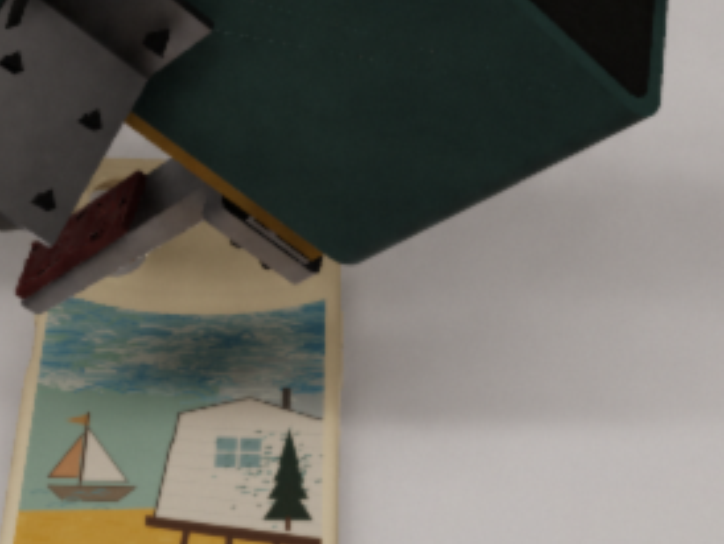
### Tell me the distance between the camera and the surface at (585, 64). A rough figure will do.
0.27 metres

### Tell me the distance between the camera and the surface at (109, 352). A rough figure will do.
0.43 metres

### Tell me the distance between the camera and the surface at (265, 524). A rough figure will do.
0.40 metres

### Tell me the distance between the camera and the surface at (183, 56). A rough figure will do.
0.29 metres

